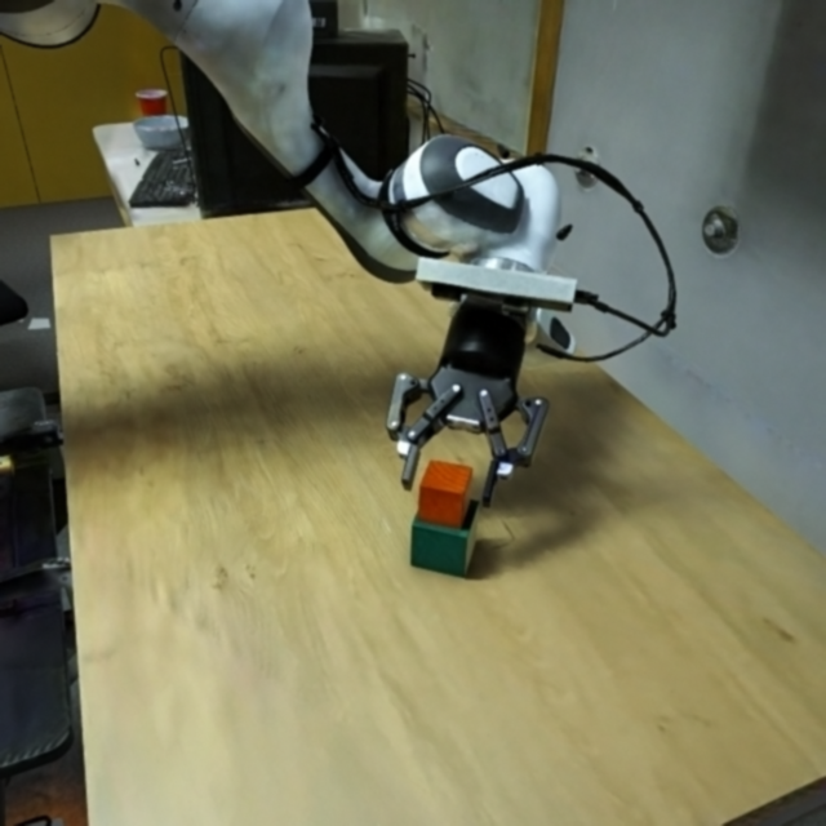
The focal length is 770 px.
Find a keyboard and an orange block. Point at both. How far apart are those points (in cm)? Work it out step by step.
Keyboard: at (146, 191), depth ≈ 197.5 cm
Orange block: at (438, 489), depth ≈ 64.0 cm
Offset across the image ≈ 95.0 cm
Depth offset = 197.5 - 64.0 = 133.5 cm
Distance = sqrt(offset across the image^2 + depth offset^2) = sqrt(95.0^2 + 133.5^2) = 163.9 cm
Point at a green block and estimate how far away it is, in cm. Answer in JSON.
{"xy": [425, 542], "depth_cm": 66.8}
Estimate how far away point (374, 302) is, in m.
1.137
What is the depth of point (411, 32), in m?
2.033
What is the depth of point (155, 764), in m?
0.527
